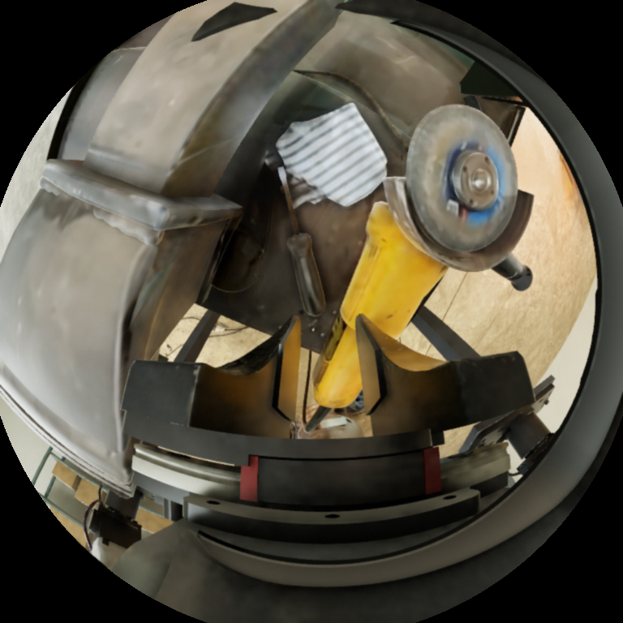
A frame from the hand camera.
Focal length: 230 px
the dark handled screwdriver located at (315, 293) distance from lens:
20 centimetres
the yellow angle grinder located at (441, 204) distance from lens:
11 centimetres
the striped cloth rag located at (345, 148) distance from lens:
15 centimetres
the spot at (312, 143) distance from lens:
15 centimetres
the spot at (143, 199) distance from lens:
5 centimetres
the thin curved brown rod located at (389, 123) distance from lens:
15 centimetres
